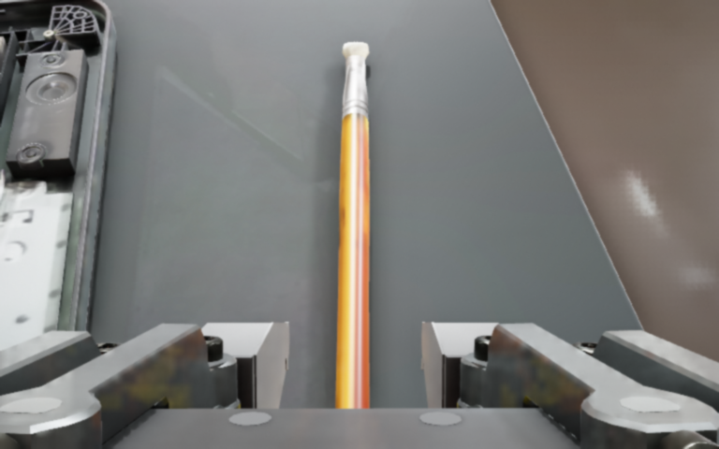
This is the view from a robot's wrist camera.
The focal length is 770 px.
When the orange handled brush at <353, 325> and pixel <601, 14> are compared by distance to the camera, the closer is the orange handled brush at <353, 325>.
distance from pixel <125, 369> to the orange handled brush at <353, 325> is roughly 125mm
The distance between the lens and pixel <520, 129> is 262mm.
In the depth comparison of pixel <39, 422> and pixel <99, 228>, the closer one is pixel <39, 422>.
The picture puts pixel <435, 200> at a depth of 240mm.
